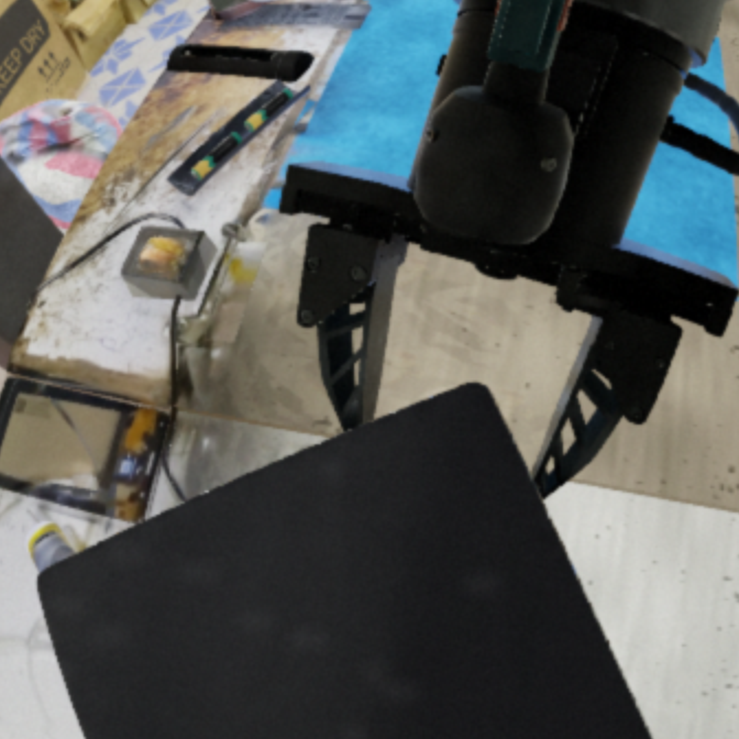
Are the camera and the small grey square block located at column 152, row 251 separated by more than 54 cm? Return a boolean.
False
Find the distance between the small grey square block located at column 152, row 251 and point column 454, row 97. Give it in cm. Tell me briefly.
Estimated: 31.5 cm.
Find the distance between point column 515, row 232 and point column 656, row 335. Give it in cm. Tell me briefly.
That's roughly 7.1 cm.
Find the distance between point column 500, row 436 and the camera. Give it in cm. Tell me briefly.
The depth is 18.2 cm.
How far back from point column 515, row 232 is point column 533, row 539 along the optical axis, in cm? Tell me briefly.
Point column 533, row 539 sits 5.4 cm further back.
what depth is point column 20, row 396 at
Give it in cm. Tell me briefly.
The camera is 38.7 cm from point column 20, row 396.
farther from camera: point column 454, row 97 than point column 82, row 113? Return a boolean.
False
depth from camera for point column 656, row 335
Give it in cm. Tell me briefly.
15.9 cm or so.
